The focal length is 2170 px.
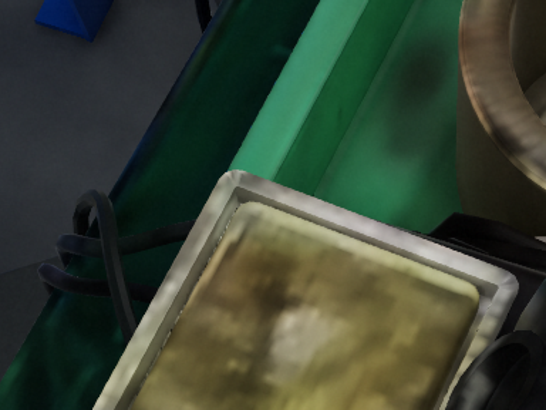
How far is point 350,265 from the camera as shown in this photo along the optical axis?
45.3 centimetres

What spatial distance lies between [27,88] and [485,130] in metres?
1.028

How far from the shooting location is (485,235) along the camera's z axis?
511mm

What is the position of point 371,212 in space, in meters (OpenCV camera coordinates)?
(0.026, 0.002, 0.573)

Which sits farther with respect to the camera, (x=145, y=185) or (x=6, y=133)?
(x=6, y=133)

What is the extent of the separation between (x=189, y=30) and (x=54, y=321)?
0.988 metres

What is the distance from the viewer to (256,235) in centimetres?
45.7

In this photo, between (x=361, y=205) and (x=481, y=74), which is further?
(x=361, y=205)

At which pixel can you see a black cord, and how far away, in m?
(120, 293), 0.518 m

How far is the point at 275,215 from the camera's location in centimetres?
45.9

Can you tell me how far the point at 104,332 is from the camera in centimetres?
56.1

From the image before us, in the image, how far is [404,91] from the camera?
592 mm

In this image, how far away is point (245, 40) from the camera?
1.987 ft

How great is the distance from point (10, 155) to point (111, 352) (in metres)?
0.946

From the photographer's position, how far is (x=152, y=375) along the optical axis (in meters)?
0.442

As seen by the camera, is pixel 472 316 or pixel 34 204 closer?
pixel 472 316

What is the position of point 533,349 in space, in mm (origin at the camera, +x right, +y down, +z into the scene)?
(48, 27, 401)

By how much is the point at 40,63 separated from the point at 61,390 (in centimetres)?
99.3
